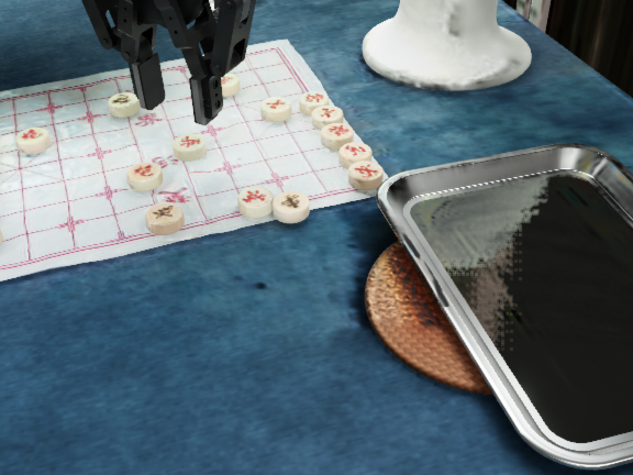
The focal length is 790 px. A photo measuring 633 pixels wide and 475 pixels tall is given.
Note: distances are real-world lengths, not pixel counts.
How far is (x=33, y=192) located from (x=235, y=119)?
169 millimetres

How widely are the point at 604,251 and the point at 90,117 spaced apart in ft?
1.36

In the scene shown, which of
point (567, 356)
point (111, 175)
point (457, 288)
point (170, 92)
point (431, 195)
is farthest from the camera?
point (170, 92)

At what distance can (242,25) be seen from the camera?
1.651 ft

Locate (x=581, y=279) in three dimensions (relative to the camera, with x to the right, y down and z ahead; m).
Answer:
(0.159, 0.025, 0.474)

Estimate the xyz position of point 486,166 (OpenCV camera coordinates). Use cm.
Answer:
(11.9, -5.0, 55.5)

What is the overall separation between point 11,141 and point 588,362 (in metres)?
0.46

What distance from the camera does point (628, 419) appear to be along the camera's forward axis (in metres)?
0.39

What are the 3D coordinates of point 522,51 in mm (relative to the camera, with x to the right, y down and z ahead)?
(182, -165, 700)

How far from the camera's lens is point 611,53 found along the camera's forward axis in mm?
793

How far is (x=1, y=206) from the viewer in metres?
0.56

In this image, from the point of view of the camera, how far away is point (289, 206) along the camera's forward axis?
0.53m

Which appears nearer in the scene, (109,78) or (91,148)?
(91,148)

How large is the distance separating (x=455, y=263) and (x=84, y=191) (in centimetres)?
27.0

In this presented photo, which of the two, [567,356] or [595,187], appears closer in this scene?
[567,356]

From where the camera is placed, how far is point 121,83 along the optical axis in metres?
0.69

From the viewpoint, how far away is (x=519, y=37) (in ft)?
2.37

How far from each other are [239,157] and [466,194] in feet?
0.57

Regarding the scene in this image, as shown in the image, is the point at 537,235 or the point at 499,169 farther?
the point at 499,169

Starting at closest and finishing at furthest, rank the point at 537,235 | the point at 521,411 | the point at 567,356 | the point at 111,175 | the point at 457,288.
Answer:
the point at 521,411
the point at 567,356
the point at 457,288
the point at 537,235
the point at 111,175

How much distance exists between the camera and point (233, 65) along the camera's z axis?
521mm

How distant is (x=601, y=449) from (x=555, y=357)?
6.0 centimetres

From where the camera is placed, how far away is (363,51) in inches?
28.50
